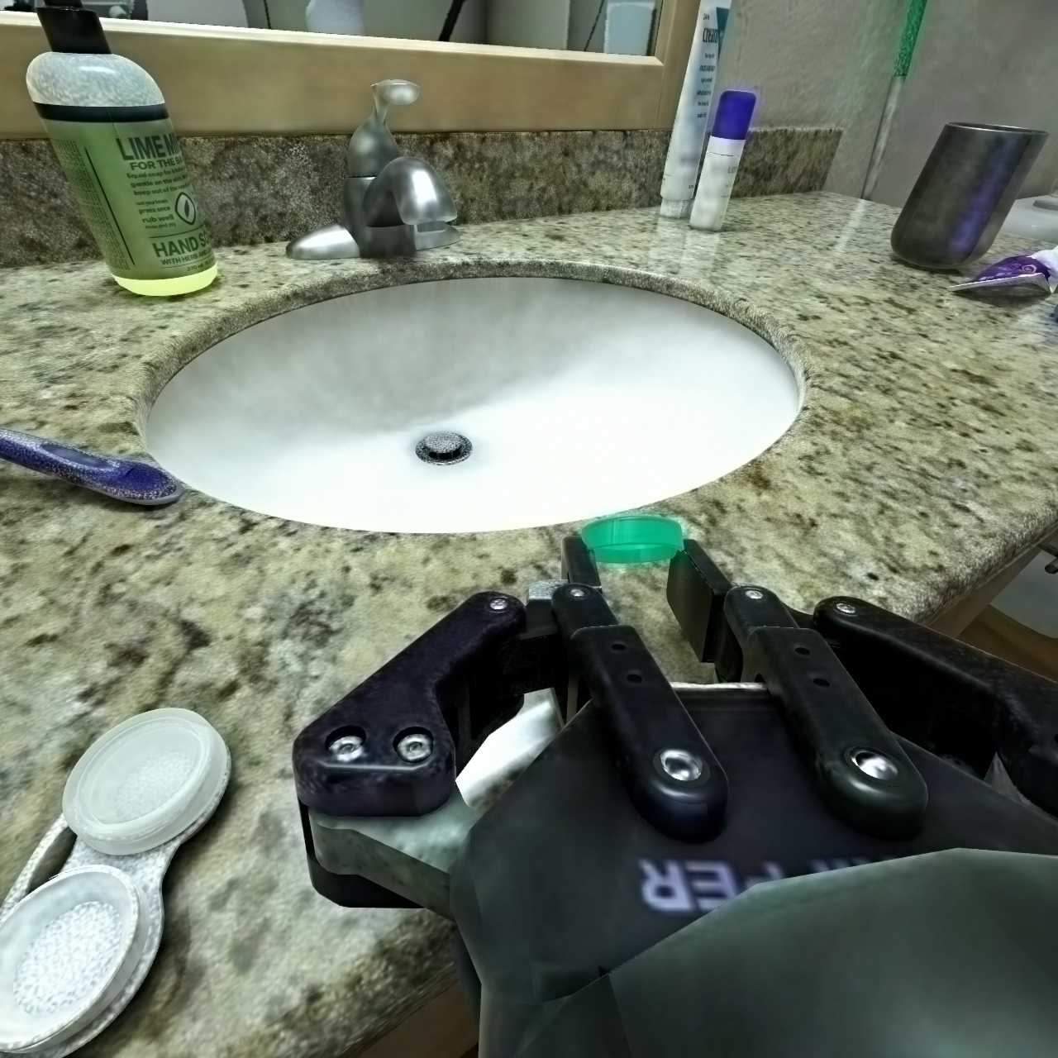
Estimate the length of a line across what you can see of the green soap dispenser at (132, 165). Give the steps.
Actual size ≈ 7.0 cm
Edges: (74, 192), (178, 145)
Size in pixels = √((178 - 74)² + (192 - 145)²) = 114 px
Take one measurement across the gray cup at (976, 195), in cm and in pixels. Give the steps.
Actual size ≈ 8.5 cm
Edges: (923, 168), (1009, 213)
Size in pixels = √((1009 - 923)² + (213 - 168)²) = 97 px
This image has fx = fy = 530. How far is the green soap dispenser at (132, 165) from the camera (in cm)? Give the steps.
Distance = focal length × actual size / size in pixels = 530 × 7.0 / 114 = 32.5 cm
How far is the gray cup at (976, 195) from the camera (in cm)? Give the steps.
Distance = focal length × actual size / size in pixels = 530 × 8.5 / 97 = 46.4 cm
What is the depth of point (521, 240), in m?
0.530
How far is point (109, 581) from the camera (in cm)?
18.4
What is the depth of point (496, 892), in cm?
6.0
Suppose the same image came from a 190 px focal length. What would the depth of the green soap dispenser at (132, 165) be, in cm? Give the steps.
Distance = focal length × actual size / size in pixels = 190 × 7.0 / 114 = 11.7 cm
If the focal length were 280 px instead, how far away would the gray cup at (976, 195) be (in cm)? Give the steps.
Distance = focal length × actual size / size in pixels = 280 × 8.5 / 97 = 24.5 cm
